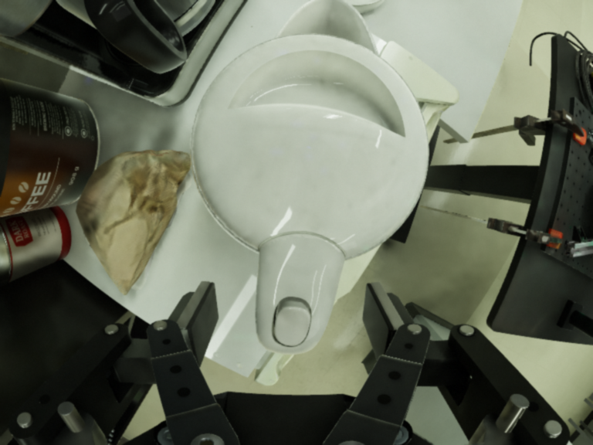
State the gripper-frame displacement from the fingertips to the coffee can @ (45,141). Report lengths in cm. -> 25.8 cm left / 10.4 cm up / 8.9 cm forward
State the gripper-frame displacement from the fingertips to the brown paper bag @ (126,193). Report lengths in cm. -> 17.2 cm left / 4.0 cm up / 12.8 cm forward
State the gripper-frame displacement from the fingertips to the surface at (154,214). Report lengths in cm. -> 15.0 cm left / 1.4 cm up / 14.7 cm forward
State the gripper-frame displacement from the fingertips to the surface at (169,83). Report lengths in cm. -> 12.8 cm left / 15.2 cm up / 14.7 cm forward
